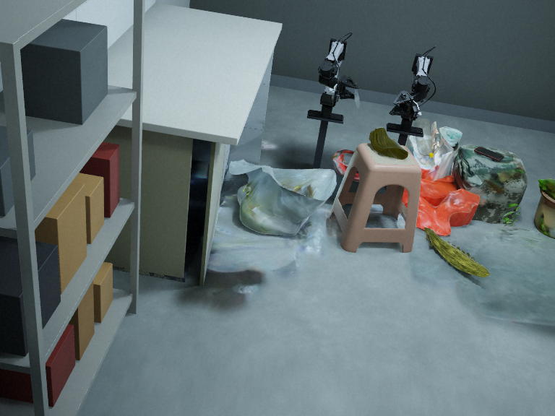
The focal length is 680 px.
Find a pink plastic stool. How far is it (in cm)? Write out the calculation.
Pixel: (370, 174)
Edges: (371, 241), (379, 153)
Size in the image = sqrt((379 - 371)^2 + (241 - 153)^2) = 88 px
True size: about 45.6 cm
Distance = focal length * true size / size in the image = 680 * 45.6 / 88 = 352.4 cm
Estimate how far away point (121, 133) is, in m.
2.743
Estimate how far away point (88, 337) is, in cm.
254.7
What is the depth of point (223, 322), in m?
2.925
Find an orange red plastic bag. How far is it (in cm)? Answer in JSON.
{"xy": [448, 209], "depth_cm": 375.2}
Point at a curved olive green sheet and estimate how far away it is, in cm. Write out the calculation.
Pixel: (381, 139)
Edges: (372, 131), (399, 159)
Size in the image = sqrt((399 - 372)^2 + (159 - 131)^2) = 39 px
True size: about 20.2 cm
Distance = focal length * true size / size in the image = 680 * 20.2 / 39 = 352.2 cm
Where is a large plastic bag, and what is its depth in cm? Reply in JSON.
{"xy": [278, 214], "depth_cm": 349.6}
